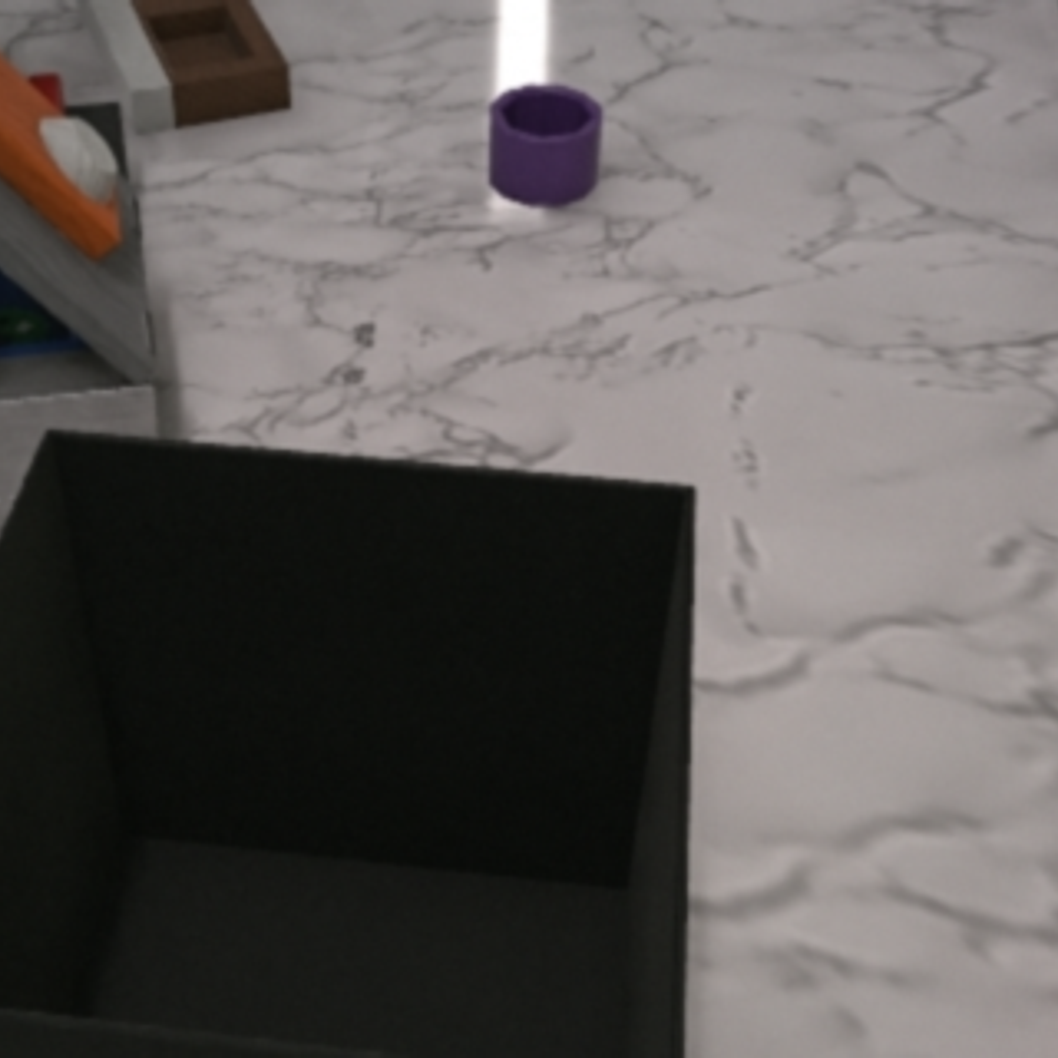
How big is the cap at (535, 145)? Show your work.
Physical size ≈ 4.4 cm
Edges: (490, 145), (601, 145)
Size in pixels = 601 - 490 = 111 px
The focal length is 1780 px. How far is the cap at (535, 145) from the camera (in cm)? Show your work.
Distance from the camera = focal length × physical size / size in pixels = 1780 × 4.4 / 111 = 70.6 cm
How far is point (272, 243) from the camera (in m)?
0.69
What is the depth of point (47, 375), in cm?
54.8
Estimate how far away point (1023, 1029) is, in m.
0.44
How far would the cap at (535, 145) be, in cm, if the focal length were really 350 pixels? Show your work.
Distance from the camera = focal length × physical size / size in pixels = 350 × 4.4 / 111 = 13.9 cm
